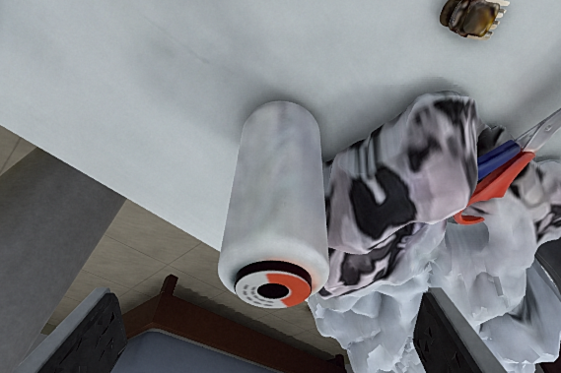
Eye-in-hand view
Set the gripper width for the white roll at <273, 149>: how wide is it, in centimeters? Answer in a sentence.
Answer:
Side to side, the width of the white roll at <273, 149> is about 4.2 centimeters.
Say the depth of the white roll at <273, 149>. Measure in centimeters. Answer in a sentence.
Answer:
The z-distance from the camera to the white roll at <273, 149> is 13.0 centimeters.
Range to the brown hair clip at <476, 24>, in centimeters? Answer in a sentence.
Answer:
The brown hair clip at <476, 24> has a depth from the camera of 13.1 centimeters.
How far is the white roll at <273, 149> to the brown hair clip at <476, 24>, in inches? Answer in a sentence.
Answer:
Measured point to point, the white roll at <273, 149> and the brown hair clip at <476, 24> are 4.5 inches apart.
